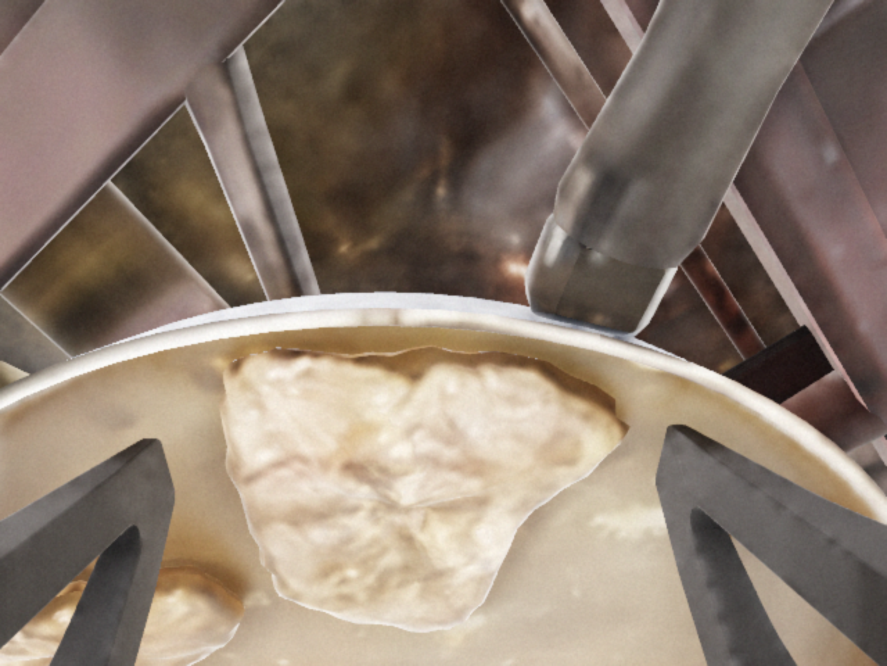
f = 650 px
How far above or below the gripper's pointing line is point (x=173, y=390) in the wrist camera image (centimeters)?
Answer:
1.1 centimeters up
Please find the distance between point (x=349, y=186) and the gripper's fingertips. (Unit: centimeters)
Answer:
approximately 12.6 centimeters
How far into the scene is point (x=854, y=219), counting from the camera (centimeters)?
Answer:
approximately 11.0 centimeters
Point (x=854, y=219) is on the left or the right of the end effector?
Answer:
right
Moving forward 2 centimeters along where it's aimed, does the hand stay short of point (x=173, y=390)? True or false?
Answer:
false
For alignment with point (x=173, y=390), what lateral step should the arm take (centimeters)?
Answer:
4.4 centimeters to the left
